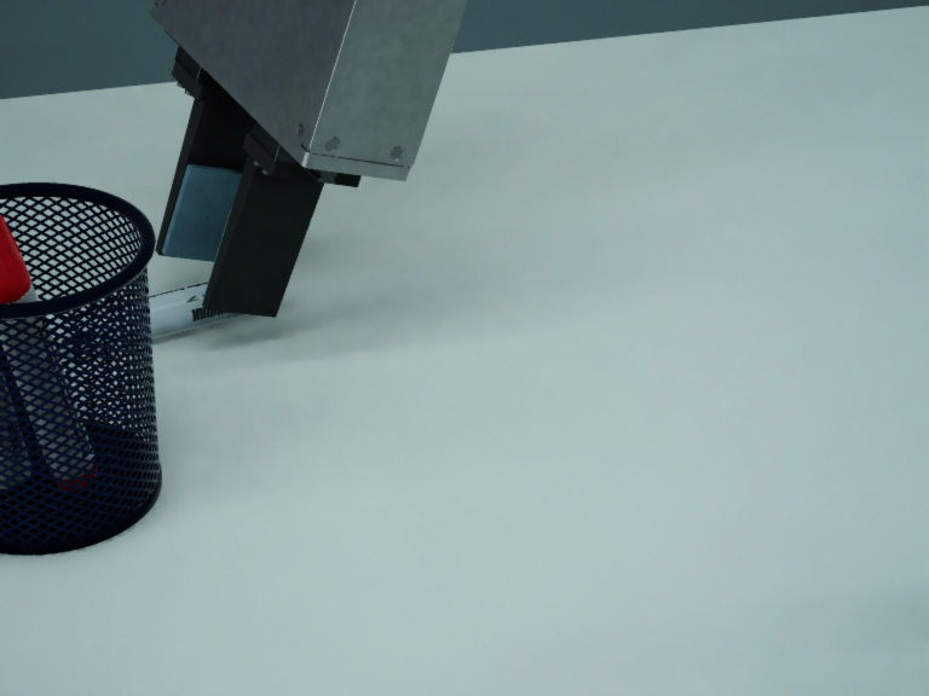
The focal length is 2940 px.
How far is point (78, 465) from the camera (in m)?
1.02
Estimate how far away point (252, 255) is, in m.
1.10
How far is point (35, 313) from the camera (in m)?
0.95
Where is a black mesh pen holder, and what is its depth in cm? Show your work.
Position in the image: (76, 516)
Opposite edges: (81, 186), (81, 548)
Apparent span = 548 - 186 = 362 px
True span ≈ 12.6 cm
Distance from the camera = focal length × true span / apparent span = 2940 × 12.6 / 362 = 102.3 cm
